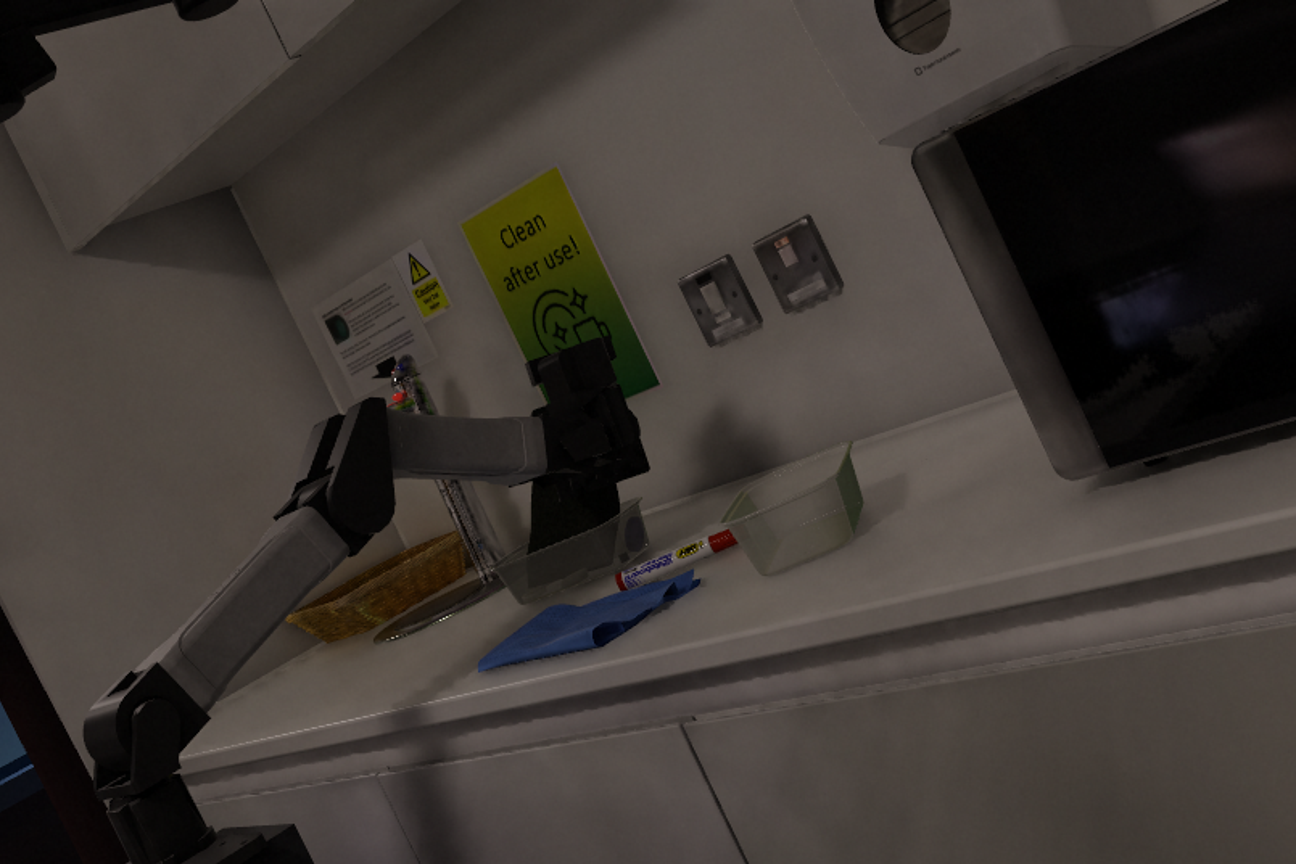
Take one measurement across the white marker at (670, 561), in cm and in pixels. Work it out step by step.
True span ≈ 9.8 cm
Edge pixels: (616, 584), (709, 546)
Apparent span = √((709 - 616)² + (584 - 546)²) = 100 px
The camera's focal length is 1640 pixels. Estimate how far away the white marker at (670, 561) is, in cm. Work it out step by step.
Depth = focal length · true span / apparent span = 1640 · 9.8 / 100 = 160.7 cm
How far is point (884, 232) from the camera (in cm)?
165.5
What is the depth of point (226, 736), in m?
1.879
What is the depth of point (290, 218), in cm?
232.6
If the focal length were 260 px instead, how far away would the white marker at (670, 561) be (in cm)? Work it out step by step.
Depth = focal length · true span / apparent span = 260 · 9.8 / 100 = 25.5 cm
